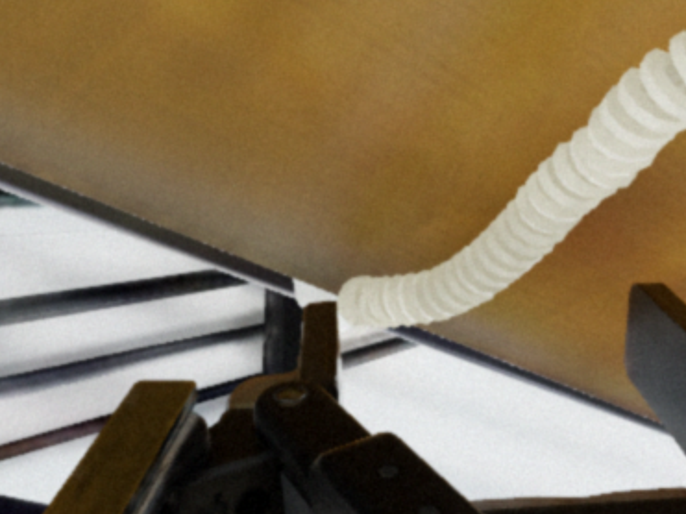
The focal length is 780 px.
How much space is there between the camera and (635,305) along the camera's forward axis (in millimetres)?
160

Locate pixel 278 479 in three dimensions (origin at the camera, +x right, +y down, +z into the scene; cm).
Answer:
(-1.0, 3.3, 11.7)

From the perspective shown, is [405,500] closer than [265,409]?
Yes

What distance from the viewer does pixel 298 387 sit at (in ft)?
0.40

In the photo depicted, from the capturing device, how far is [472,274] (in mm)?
173

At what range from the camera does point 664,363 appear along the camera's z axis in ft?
0.48

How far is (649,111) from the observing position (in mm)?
119

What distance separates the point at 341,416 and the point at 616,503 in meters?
0.04

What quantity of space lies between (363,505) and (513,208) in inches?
3.36

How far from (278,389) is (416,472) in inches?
1.38

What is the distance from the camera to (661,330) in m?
0.15

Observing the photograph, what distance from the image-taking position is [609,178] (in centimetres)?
13.5

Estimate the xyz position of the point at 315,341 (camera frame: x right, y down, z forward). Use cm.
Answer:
(-0.5, 1.5, 14.2)

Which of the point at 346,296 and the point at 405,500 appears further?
the point at 346,296

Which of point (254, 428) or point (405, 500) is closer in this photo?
point (405, 500)

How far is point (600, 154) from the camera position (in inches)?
5.22

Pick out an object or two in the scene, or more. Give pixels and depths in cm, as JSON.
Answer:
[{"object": "coiled handset cord", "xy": [640, 111], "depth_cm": 11.9}]

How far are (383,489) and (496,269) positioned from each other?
8.5cm
